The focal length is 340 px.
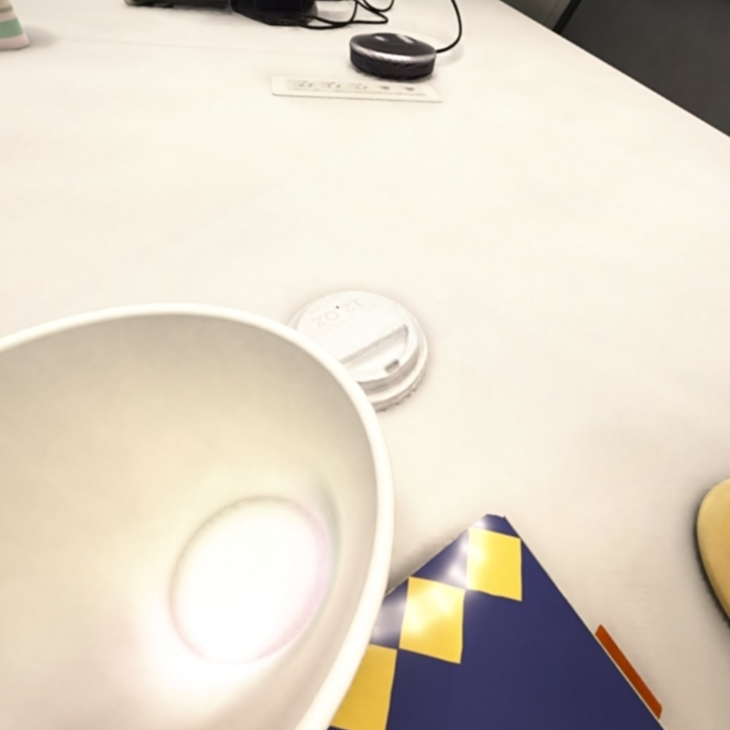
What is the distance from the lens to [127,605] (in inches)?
4.65

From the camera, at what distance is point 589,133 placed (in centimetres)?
44.0

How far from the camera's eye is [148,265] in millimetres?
254

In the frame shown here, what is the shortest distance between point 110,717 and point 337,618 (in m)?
0.07

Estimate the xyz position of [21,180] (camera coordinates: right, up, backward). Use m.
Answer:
(-0.284, 0.156, -0.306)

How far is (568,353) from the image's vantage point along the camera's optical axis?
221mm

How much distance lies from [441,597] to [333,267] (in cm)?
21.8

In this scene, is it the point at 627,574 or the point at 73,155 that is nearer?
the point at 627,574

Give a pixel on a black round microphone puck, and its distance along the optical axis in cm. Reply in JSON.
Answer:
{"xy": [384, 59], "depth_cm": 48.3}

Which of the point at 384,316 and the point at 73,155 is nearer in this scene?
the point at 384,316

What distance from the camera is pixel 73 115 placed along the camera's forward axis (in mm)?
379

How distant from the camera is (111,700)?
0.09 meters

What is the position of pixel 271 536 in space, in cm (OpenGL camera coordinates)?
(-3.8, -7.2, -15.2)

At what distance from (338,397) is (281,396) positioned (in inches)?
1.09

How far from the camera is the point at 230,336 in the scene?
8.3 centimetres

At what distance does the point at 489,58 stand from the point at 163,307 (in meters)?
0.84

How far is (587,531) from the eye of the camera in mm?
160

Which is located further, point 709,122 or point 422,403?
point 709,122
